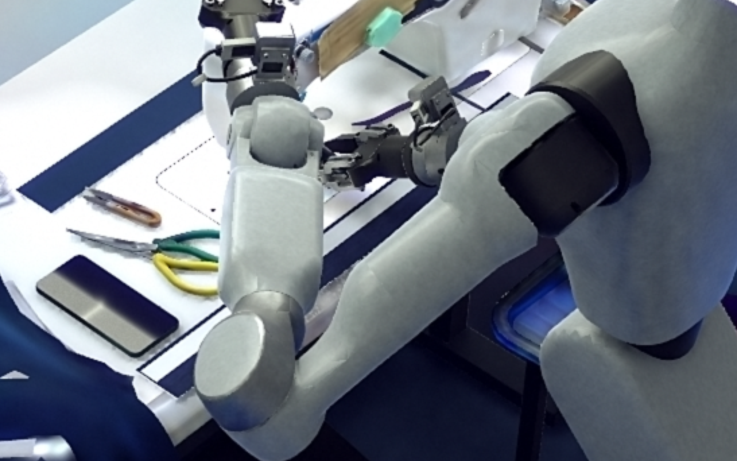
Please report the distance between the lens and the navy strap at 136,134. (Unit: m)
3.45 m.

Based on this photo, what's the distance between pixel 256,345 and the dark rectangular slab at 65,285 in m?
0.59 m.

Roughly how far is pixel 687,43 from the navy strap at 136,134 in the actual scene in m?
0.93 m.

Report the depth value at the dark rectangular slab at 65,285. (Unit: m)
3.25 m.

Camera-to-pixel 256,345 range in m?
2.70 m.

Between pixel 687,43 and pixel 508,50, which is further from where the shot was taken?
Pixel 508,50.

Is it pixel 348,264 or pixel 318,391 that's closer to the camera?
Pixel 318,391.

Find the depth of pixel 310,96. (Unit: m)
3.52 m.

